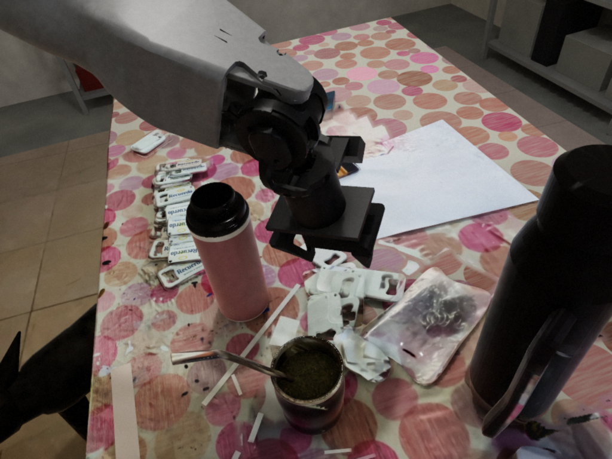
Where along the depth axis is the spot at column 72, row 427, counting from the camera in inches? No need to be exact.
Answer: 43 inches
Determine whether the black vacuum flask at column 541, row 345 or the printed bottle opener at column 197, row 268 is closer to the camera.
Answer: the black vacuum flask
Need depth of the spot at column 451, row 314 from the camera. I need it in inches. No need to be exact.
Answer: 23 inches
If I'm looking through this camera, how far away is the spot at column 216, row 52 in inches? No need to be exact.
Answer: 13 inches
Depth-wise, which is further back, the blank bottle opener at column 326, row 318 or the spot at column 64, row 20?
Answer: the blank bottle opener at column 326, row 318
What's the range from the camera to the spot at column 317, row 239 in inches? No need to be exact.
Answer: 18 inches
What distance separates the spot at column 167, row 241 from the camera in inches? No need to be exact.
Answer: 30 inches
